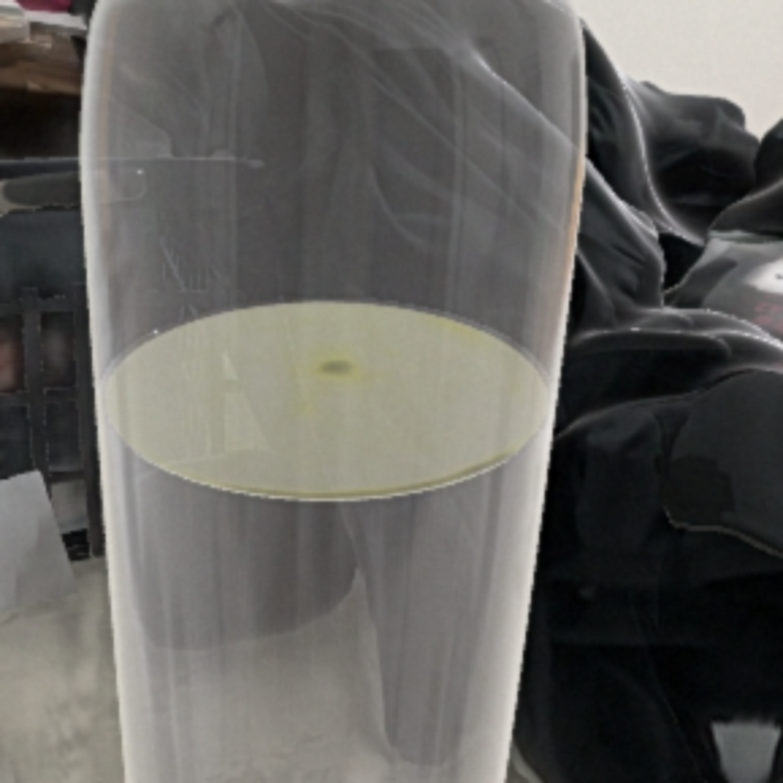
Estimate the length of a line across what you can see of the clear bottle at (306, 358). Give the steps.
True span ~ 7.9 cm
Edge pixels: (92, 358), (560, 358)
Span in the image = 560 - 92 = 468 px
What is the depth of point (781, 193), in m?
0.550
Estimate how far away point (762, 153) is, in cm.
61.3
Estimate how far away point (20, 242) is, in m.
0.383
